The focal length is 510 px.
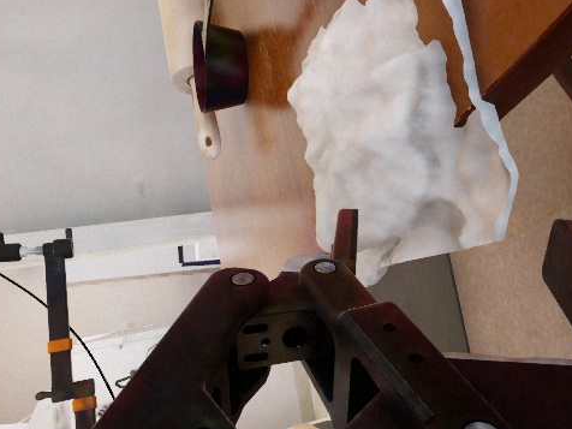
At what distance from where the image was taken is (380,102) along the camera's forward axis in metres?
0.185

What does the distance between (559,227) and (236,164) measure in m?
0.455

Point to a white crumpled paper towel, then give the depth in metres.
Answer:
(389, 89), 0.182 metres

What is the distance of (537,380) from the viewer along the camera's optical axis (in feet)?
0.286

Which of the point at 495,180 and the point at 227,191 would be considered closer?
the point at 495,180

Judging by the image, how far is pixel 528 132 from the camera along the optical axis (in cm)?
114.2

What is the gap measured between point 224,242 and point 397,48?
0.560 meters

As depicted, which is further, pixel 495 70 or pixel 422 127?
pixel 422 127

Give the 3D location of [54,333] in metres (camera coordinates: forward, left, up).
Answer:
(0.828, 0.346, -0.180)

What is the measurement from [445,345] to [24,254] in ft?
4.051

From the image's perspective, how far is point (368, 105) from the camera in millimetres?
190

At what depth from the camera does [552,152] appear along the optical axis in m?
1.077

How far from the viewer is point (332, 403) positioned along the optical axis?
0.358 ft

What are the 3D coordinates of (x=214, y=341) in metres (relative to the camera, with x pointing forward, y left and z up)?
(0.097, 0.013, -0.023)

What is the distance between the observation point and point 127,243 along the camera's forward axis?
2024 mm

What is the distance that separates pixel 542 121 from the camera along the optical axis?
3.588 ft

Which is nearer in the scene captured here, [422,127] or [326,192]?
[422,127]

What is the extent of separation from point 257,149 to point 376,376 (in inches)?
15.53

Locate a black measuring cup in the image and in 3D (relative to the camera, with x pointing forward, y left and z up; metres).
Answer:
[232, 76], at (0.454, 0.045, 0.121)
